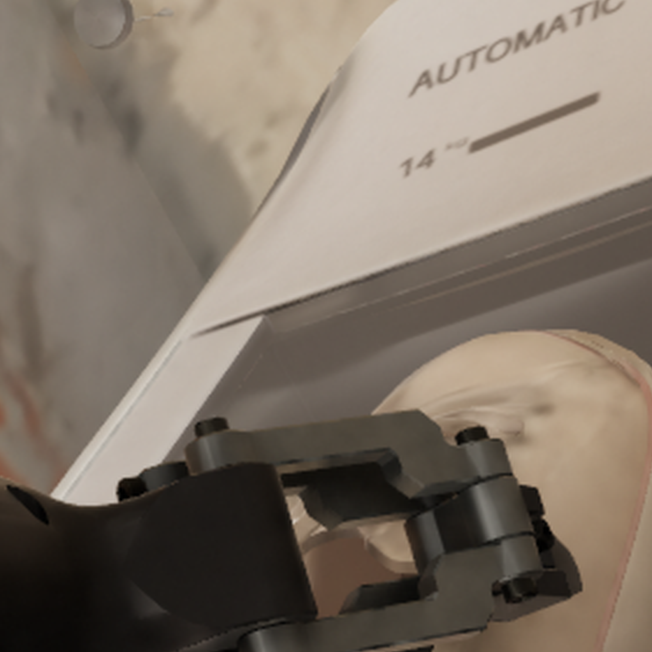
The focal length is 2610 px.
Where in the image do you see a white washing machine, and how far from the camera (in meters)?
[518, 80], 0.847 meters

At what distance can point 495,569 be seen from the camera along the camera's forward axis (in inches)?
15.97

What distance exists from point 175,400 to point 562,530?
30.6 centimetres

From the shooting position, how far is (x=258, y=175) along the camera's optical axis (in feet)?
3.940

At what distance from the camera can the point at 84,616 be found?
0.373 meters

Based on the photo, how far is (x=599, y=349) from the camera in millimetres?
600

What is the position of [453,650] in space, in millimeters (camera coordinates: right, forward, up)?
(22, 462, -57)

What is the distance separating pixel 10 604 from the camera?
0.358 metres

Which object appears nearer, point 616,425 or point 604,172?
point 616,425

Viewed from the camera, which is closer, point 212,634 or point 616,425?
point 212,634

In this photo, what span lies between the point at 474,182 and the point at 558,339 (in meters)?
0.226

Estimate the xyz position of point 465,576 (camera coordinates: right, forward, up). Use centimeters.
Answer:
(2.1, 40.3, -3.8)

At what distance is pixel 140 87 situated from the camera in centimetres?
120.7

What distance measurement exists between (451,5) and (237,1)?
0.274m

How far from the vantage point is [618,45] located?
32.41 inches

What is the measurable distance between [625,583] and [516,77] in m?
0.347

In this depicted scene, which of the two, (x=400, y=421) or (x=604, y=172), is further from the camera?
(x=604, y=172)

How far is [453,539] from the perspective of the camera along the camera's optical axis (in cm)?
41.6
